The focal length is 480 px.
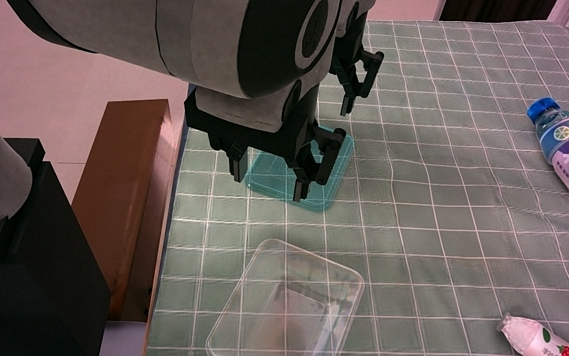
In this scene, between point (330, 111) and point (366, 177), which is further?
point (330, 111)

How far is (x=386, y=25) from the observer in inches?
34.96

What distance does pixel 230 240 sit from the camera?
1.870 feet

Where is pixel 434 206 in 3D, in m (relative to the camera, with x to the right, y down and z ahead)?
(0.194, 0.036, 0.622)

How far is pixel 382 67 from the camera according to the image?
80.6 centimetres

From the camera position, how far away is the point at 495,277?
22.03 inches

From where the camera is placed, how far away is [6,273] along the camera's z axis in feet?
1.894

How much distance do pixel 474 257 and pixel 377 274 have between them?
0.125 m

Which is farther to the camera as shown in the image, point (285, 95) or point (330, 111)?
point (330, 111)

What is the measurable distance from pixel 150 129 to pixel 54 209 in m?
0.781

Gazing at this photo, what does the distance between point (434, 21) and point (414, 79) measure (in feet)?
0.622

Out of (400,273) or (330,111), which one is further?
(330,111)

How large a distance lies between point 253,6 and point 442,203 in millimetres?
474

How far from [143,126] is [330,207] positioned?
94.7 centimetres

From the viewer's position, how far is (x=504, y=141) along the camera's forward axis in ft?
2.323

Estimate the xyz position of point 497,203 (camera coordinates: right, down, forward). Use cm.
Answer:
(27.8, 3.4, 62.9)

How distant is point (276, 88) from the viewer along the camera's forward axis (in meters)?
0.266

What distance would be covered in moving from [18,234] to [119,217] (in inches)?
25.66

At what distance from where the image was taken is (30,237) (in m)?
0.581

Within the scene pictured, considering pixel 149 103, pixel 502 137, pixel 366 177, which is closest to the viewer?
pixel 366 177

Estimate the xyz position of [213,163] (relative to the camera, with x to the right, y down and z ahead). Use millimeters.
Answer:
(-95, -19, 645)

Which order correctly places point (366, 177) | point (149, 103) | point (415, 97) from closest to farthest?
point (366, 177) → point (415, 97) → point (149, 103)

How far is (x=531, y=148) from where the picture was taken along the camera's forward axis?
27.65 inches
